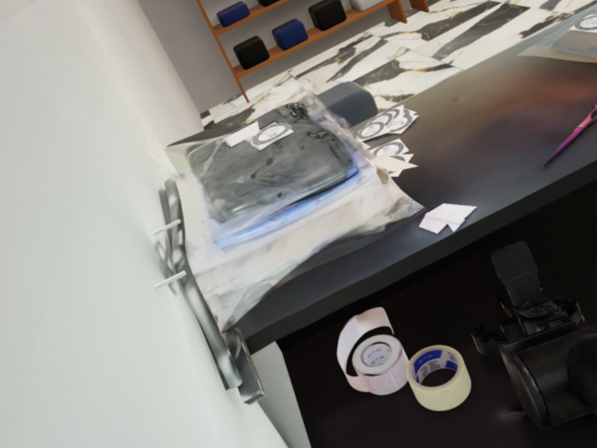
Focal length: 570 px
Distance of the bagged garment near [307, 162] relative to the packing tape roll near [443, 400]?
Answer: ~17.3 inches.
What is the depth value of the bagged garment near [307, 162]?
Answer: ~27.2 inches.
Is the point at [425, 397] out past 20 inches from the camera?
Answer: Yes.
Q: distance between the point at [477, 77] and the point at [490, 338]?
Answer: ~17.5 inches.
Compute the depth of the packing tape roll near [443, 400] in camera coordinates.
Answer: ~34.2 inches.
How far off is the point at [487, 170] from the point at [561, 163]?
Answer: ~3.5 inches.
Need to know the nearer one: the point at [477, 77] or the point at [416, 181].
Answer: The point at [416, 181].
For this image, determine the depth of the point at [487, 170].
Answer: ~29.1 inches.
